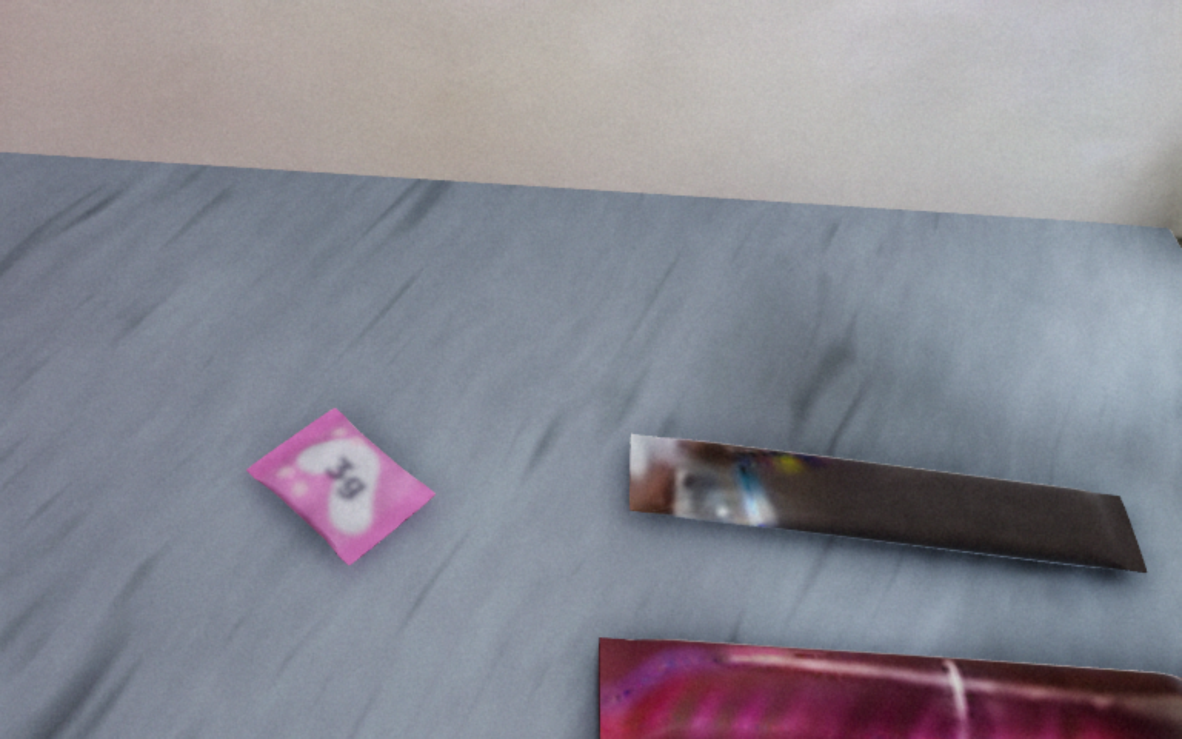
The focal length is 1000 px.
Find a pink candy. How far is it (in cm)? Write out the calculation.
Location: (340, 471)
Opposite edges: (304, 521), (375, 445)
Size in pixels = √((375 - 304)² + (521 - 445)²) = 104 px
Physical size ≈ 2.4 cm
Depth = focal length × physical size / size in pixels = 1000 × 2.4 / 104 = 23.1 cm
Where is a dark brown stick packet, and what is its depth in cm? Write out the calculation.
Location: (1004, 519)
Opposite edges: (629, 471), (1133, 533)
Size in pixels = √((1133 - 629)² + (533 - 471)²) = 508 px
Physical size ≈ 12.7 cm
Depth = focal length × physical size / size in pixels = 1000 × 12.7 / 508 = 25.0 cm
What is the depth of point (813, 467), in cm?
24.4
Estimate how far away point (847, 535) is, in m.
0.239
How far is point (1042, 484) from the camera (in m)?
0.253
